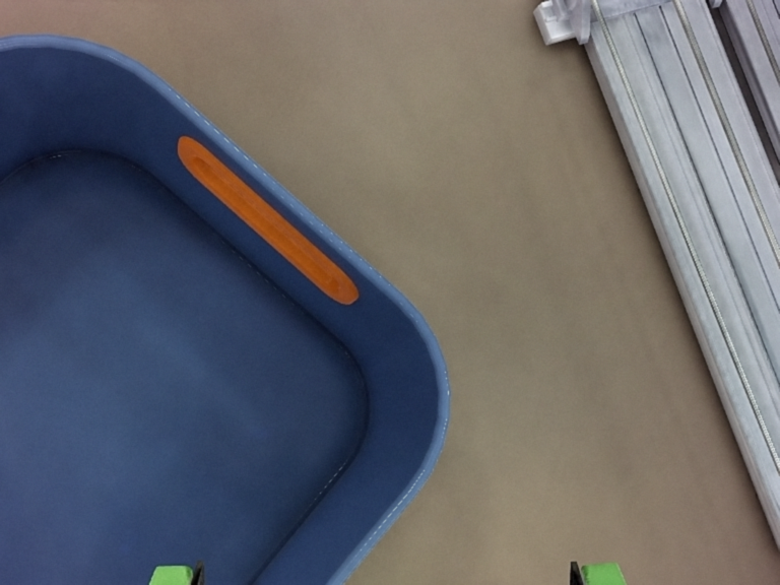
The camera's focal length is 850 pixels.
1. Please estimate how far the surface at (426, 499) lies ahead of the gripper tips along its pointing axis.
7.0 inches
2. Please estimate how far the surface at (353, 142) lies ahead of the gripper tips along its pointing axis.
9.3 inches
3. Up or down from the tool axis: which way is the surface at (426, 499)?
down
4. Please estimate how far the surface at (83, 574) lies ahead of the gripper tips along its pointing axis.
5.3 inches
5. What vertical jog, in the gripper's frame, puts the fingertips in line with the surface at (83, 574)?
down 3.7 inches
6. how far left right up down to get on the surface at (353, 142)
left 0.6 inches, then up 2.0 inches
